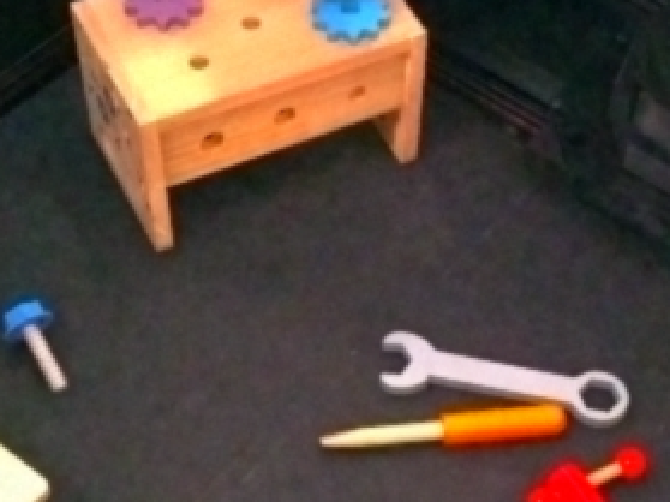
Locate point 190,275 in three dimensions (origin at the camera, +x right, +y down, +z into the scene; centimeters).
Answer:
(-9.8, 1.6, 113.5)

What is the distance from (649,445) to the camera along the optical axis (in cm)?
105.3

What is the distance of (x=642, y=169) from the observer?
114.0 cm

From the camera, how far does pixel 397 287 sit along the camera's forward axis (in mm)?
1131

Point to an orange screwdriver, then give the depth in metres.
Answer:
(486, 428), 1.039 metres

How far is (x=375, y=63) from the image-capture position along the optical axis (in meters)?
1.114

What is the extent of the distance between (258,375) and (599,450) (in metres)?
0.224

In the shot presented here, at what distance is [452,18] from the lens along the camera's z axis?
1.305m

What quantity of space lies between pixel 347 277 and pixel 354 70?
14.1 cm

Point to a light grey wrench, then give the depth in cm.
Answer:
(433, 366), 107.7 cm

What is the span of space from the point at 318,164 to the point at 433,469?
267 mm

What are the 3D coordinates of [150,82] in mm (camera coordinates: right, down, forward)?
(-119, -108, 1072)

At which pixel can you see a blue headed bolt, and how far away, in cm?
(34,318), 107.3 cm

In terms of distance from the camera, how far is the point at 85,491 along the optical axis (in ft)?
3.367

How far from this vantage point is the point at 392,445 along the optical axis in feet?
3.446

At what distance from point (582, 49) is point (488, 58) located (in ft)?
0.245

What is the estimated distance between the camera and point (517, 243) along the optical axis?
115.7cm
